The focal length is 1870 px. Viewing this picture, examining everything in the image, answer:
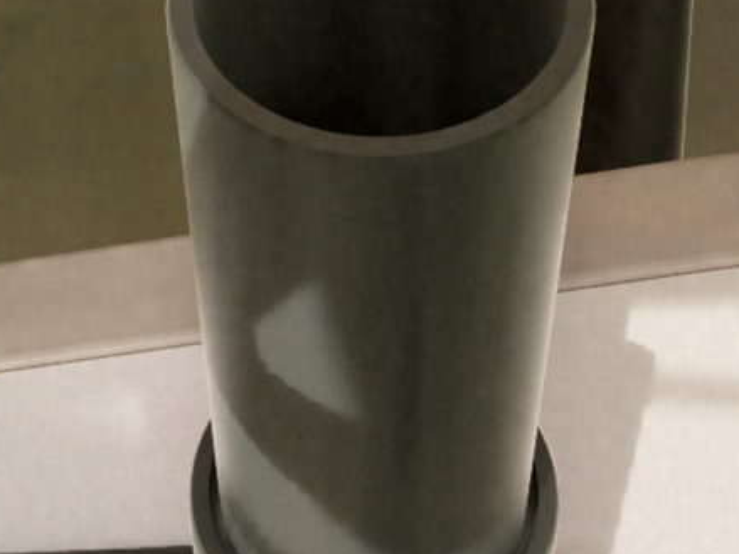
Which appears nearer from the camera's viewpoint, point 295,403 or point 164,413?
point 295,403

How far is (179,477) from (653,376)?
0.162 feet

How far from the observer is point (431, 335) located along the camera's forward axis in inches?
4.82

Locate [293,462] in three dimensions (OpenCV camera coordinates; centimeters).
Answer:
(-0.6, 1.3, 13.8)

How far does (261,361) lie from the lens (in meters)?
0.129

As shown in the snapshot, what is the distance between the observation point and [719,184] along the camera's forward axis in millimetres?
174

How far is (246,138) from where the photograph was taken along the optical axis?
4.31 inches

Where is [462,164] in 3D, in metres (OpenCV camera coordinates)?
(0.005, -0.007, 0.109)

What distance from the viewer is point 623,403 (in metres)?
0.189

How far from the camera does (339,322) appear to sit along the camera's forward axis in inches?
4.76

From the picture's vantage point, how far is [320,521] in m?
0.143

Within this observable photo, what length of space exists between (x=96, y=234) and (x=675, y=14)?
1.088 ft

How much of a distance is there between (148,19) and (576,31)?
15.37 inches

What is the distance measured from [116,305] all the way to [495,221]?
0.069m

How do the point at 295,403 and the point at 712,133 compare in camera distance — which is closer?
the point at 295,403

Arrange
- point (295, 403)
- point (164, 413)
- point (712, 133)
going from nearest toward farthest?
1. point (295, 403)
2. point (164, 413)
3. point (712, 133)

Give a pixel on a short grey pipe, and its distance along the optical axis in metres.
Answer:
(359, 443), 0.133 metres

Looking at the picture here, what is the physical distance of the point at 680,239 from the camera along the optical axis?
171 millimetres
